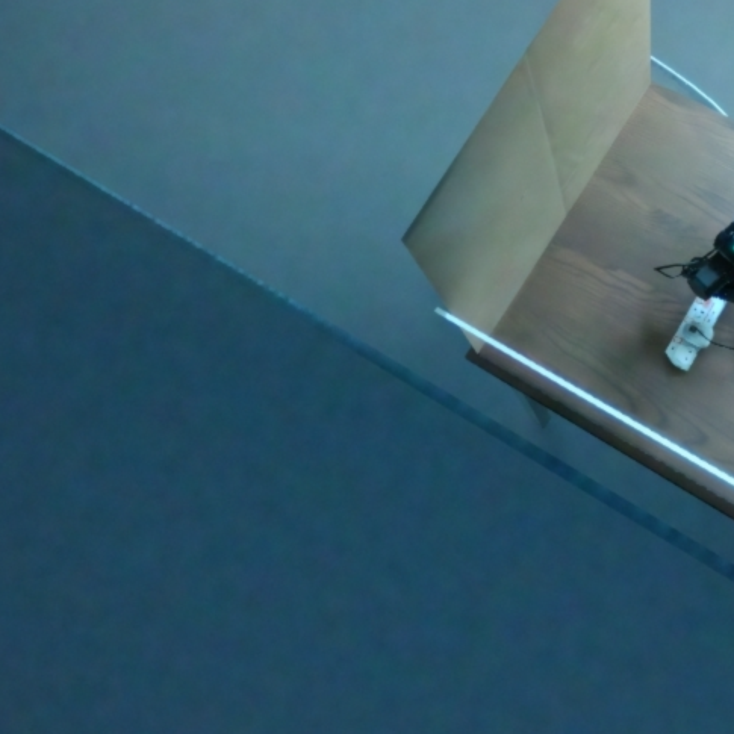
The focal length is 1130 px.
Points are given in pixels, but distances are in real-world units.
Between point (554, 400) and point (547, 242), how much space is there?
390mm

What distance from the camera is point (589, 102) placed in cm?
245.1

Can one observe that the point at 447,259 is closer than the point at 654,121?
Yes

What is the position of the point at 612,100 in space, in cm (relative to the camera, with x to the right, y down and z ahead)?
(57.1, -62.0, 258.4)

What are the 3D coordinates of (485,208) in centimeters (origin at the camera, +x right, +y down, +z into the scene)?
(23.6, -31.7, 224.2)

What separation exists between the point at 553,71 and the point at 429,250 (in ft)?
1.44

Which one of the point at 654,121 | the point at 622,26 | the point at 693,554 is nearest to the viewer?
the point at 622,26

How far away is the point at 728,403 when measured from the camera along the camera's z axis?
8.287ft

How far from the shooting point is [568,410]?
2622 mm

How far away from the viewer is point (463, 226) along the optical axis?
219.6 cm

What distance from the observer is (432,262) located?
215.4 centimetres

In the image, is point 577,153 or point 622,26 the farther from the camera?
point 577,153

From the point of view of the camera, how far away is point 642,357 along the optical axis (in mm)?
2607

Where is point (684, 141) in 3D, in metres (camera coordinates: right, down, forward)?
(0.780, -0.553, 2.716)

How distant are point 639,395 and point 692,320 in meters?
0.21

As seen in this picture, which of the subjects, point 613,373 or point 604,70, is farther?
point 613,373

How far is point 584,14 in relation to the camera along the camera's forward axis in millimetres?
2157

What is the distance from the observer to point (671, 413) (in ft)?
8.38

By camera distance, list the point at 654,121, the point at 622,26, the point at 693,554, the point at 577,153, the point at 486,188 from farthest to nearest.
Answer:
the point at 693,554 → the point at 654,121 → the point at 577,153 → the point at 622,26 → the point at 486,188

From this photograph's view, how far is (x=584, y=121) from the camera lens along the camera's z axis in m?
2.49

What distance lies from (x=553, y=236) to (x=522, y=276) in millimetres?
137

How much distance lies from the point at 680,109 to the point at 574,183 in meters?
0.35

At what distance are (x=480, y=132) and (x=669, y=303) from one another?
0.83 meters
